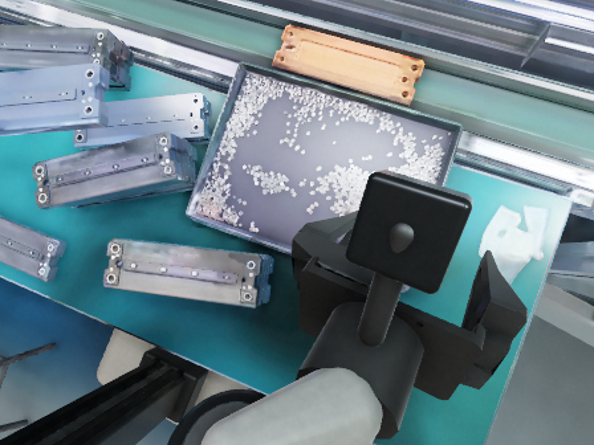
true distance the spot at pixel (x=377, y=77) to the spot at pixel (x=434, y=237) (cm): 33.2
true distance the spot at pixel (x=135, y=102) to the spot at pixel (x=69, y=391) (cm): 123.2
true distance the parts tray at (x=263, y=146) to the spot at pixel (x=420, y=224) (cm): 31.9
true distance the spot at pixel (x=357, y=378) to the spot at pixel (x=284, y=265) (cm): 26.6
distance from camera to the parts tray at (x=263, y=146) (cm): 44.1
